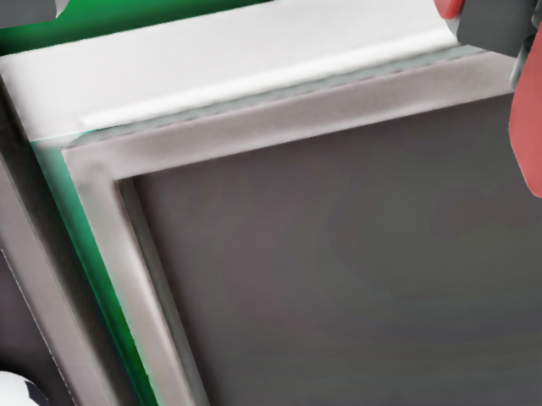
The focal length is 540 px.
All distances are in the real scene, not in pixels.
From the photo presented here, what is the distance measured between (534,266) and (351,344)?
0.314 feet

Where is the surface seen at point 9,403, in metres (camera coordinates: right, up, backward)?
(-0.122, -0.094, -0.253)

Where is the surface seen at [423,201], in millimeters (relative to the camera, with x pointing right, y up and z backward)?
(70, 1, -247)

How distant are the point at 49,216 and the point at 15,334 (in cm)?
7.3

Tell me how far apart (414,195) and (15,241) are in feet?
0.595

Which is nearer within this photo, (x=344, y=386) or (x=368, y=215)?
(x=368, y=215)

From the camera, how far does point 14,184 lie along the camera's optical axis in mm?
234

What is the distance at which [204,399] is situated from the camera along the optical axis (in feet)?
0.933

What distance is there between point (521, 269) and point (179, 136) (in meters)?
0.170

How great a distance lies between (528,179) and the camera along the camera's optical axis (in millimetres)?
82

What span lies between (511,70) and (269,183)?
11.0 centimetres

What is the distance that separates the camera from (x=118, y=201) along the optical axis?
0.765 ft

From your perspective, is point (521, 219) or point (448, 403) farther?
point (448, 403)

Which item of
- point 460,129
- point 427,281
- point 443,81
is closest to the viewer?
point 443,81

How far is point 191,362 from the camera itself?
0.277 meters

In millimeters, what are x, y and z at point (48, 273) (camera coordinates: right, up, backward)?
(-102, -32, -247)

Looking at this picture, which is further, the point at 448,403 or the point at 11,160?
the point at 448,403

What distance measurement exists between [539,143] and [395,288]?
0.190 meters

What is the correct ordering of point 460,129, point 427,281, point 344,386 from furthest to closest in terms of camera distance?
point 344,386 > point 427,281 > point 460,129

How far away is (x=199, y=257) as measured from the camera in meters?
0.262

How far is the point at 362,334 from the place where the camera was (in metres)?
0.272

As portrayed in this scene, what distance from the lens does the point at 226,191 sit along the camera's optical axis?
9.83 inches

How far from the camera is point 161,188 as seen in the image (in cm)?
25.0
